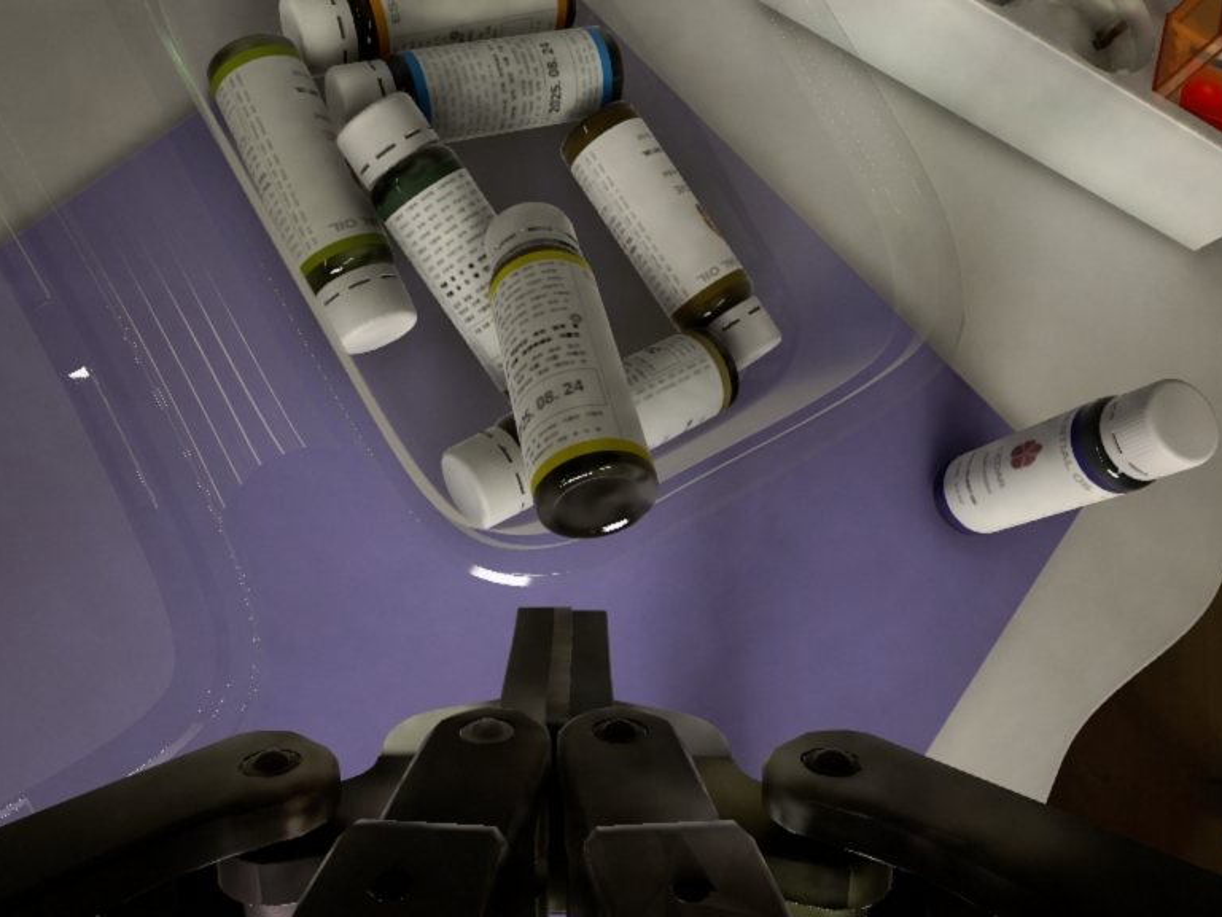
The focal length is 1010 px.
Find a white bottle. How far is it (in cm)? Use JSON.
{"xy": [576, 421], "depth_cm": 18.5}
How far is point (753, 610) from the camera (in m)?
0.271
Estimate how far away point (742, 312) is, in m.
0.264
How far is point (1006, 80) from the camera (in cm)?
32.3
